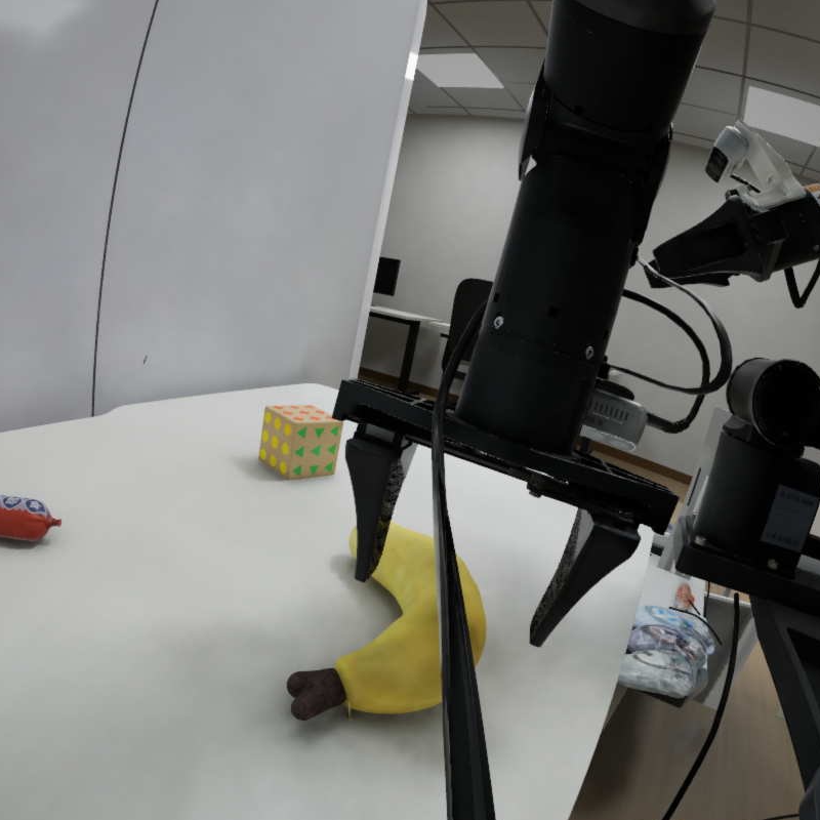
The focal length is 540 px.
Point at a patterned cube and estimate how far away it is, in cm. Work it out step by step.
Position in the image: (292, 444)
Edges: (261, 437), (339, 447)
Size in pixels = √((339 − 261)² + (447 − 437)²) = 79 px
Actual size ≈ 7.7 cm
Distance from the camera = focal length × actual size ÷ size in pixels = 540 × 7.7 ÷ 79 = 52.6 cm
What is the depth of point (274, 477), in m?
0.500
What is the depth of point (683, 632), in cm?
100.5
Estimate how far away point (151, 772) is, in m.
0.184
